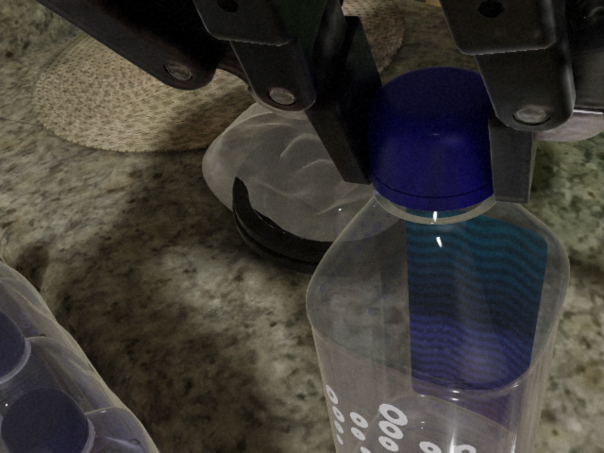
How far is the point at x=444, y=166 from where the picture was taken (inches)? Format: JSON
Answer:
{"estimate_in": 4.9}
How far is the point at x=80, y=278 from where the picture was taken (inches)? Format: JSON
Answer:
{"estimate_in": 15.4}
How far is the point at x=499, y=150 from where the picture was taken (inches)? Format: JSON
Answer:
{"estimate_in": 4.5}
How far is the point at x=402, y=118 from where the picture was taken (inches)? Format: JSON
Answer:
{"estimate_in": 4.9}
How far is the point at x=63, y=29 from where the picture was taken (inches)? Format: JSON
Answer:
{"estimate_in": 27.7}
How far is the point at x=576, y=171 from where the picture was taken (inches)? Format: JSON
Answer:
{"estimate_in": 15.7}
Work out how far the point at x=175, y=276 is from the camera's viewpoint. In inches, please. Format: JSON
Answer:
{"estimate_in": 15.0}
For the log: distance between the point at x=80, y=278 and the point at x=63, y=29 (inches)? Format: JSON
Answer:
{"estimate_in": 16.9}
